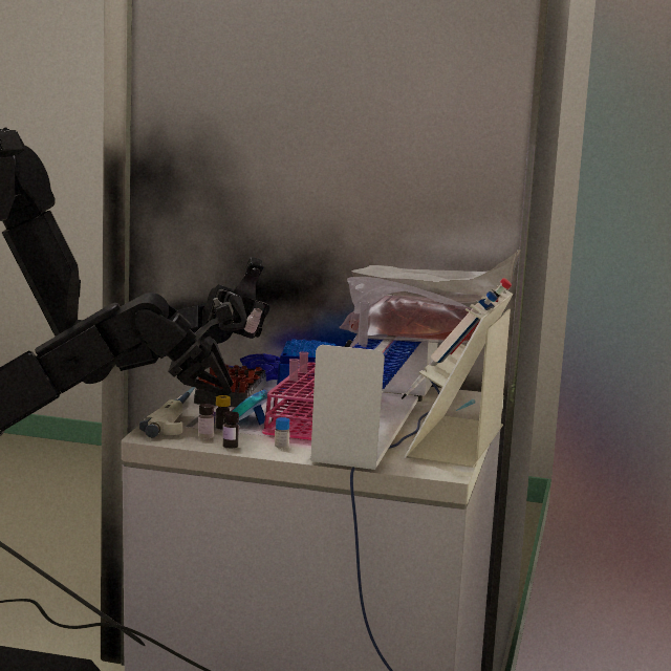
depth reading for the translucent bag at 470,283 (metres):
1.83
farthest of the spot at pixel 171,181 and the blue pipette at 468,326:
spot at pixel 171,181
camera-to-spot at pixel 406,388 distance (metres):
2.00
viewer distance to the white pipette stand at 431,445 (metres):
1.74
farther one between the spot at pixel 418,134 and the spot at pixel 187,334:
spot at pixel 418,134
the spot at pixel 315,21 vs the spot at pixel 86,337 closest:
spot at pixel 86,337
